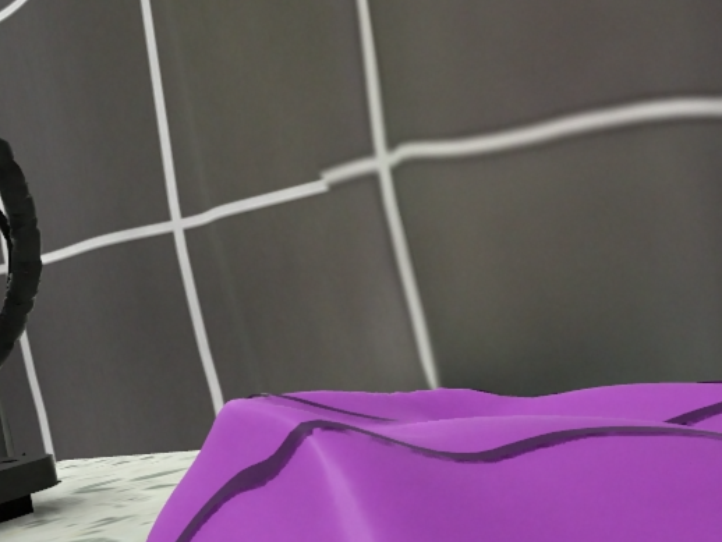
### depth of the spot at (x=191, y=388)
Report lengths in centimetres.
That's 50.3 cm.

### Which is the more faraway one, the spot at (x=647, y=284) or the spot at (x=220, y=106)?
The spot at (x=220, y=106), it's more distant.

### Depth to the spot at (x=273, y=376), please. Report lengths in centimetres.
The depth is 46.8 cm.

